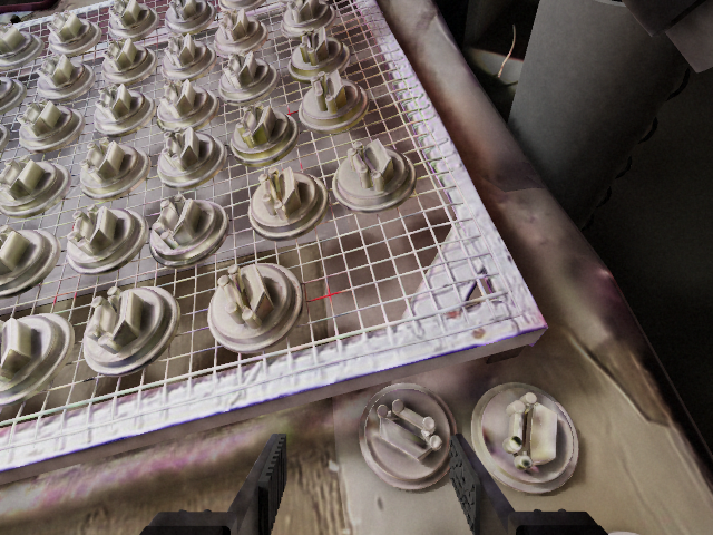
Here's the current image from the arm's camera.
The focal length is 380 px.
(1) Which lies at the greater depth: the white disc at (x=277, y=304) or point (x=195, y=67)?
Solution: Point (x=195, y=67)
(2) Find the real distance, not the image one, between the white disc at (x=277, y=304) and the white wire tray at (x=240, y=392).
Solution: 5.8cm
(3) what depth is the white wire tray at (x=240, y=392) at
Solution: 23.0cm
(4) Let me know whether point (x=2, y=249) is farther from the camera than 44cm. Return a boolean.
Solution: False
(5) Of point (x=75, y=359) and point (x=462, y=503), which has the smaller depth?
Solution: Point (x=462, y=503)
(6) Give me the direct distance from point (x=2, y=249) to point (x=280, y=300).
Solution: 23.0cm
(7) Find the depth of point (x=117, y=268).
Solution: 30.0cm
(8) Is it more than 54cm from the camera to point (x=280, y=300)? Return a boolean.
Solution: False
